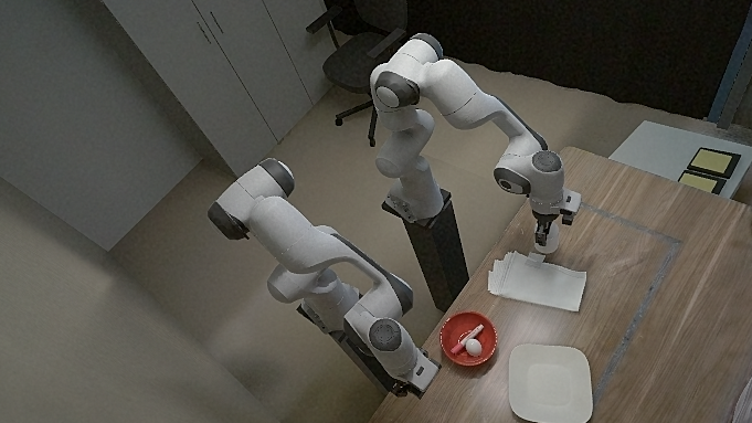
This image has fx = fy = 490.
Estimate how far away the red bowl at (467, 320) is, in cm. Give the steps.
Actual size ≈ 16.6 cm
Edge pixels: (439, 338), (496, 338)
Size in the image = 496 − 439 = 57 px
Distance from the camera = focal length × actual size ÷ size in the image = 490 × 16.6 ÷ 57 = 142.7 cm
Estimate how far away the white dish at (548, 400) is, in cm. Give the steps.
Actual size ≈ 21.1 cm
Edge pixels: (509, 384), (590, 384)
Size in the image = 590 − 509 = 81 px
Distance from the camera = focal length × actual size ÷ size in the image = 490 × 21.1 ÷ 81 = 127.6 cm
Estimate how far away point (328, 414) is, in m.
2.357
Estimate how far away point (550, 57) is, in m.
3.007
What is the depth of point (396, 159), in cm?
147.2
